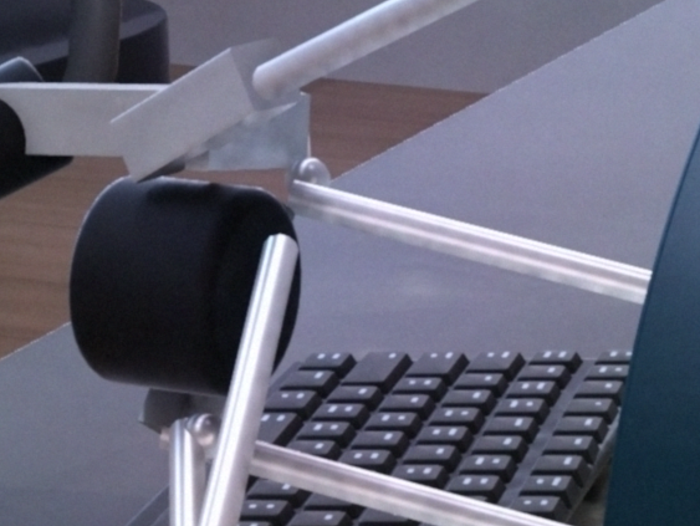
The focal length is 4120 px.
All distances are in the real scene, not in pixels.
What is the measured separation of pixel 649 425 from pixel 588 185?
94.4 cm

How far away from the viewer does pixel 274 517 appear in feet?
3.746

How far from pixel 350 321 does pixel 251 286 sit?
0.538 metres

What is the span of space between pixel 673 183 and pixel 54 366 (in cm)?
31.4

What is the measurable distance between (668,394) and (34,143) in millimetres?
368

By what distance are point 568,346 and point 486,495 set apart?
0.208 metres

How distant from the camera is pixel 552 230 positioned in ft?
4.891

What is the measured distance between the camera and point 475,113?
167.0 centimetres

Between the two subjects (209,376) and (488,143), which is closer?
(209,376)

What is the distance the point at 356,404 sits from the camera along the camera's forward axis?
4.091 feet

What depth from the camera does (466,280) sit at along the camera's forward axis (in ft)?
4.687

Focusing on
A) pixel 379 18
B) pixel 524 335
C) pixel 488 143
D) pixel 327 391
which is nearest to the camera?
pixel 379 18

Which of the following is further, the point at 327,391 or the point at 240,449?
the point at 327,391

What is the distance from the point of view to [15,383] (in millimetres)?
1320

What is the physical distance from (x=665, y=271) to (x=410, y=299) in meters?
0.791

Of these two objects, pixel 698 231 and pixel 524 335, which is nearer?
pixel 698 231

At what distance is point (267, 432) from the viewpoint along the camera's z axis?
122.6 cm

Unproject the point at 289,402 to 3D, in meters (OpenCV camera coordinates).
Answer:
(-0.019, 0.042, 1.256)

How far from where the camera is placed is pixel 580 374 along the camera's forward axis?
127.3 centimetres

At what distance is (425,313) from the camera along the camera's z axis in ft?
4.557

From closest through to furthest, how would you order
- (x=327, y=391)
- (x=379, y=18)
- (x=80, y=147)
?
(x=379, y=18), (x=80, y=147), (x=327, y=391)

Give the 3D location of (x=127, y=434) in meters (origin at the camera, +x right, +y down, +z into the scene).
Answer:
(-0.068, 0.053, 1.266)

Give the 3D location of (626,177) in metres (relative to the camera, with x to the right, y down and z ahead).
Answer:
(0.105, -0.033, 1.565)
